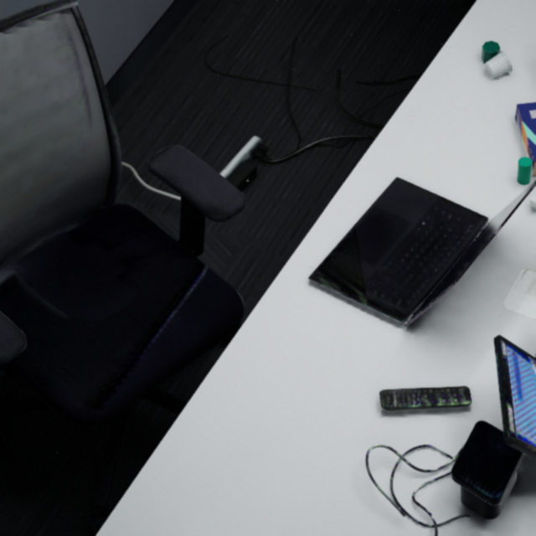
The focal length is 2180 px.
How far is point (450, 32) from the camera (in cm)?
612.3
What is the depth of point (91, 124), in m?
4.868
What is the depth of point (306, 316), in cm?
442.1
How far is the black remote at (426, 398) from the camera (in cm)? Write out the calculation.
True span ≈ 17.6 cm
Edge pixels: (380, 401), (470, 396)
Span in pixels = √((470 - 380)² + (401 - 396)²) = 90 px
Distance from the camera = focal length × true span / span in pixels = 2180 × 17.6 / 90 = 426.3 cm
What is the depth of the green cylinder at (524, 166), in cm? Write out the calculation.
True span ≈ 6.3 cm
Edge pixels: (523, 184), (525, 156)
Span in pixels = √((525 - 523)² + (184 - 156)²) = 28 px
Distance from the camera = focal length × true span / span in pixels = 2180 × 6.3 / 28 = 490.5 cm
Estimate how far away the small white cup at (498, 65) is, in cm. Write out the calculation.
True span ≈ 5.6 cm
Edge pixels: (488, 72), (509, 59)
Span in pixels = √((509 - 488)² + (72 - 59)²) = 25 px
Distance from the camera = focal length × true span / span in pixels = 2180 × 5.6 / 25 = 488.3 cm
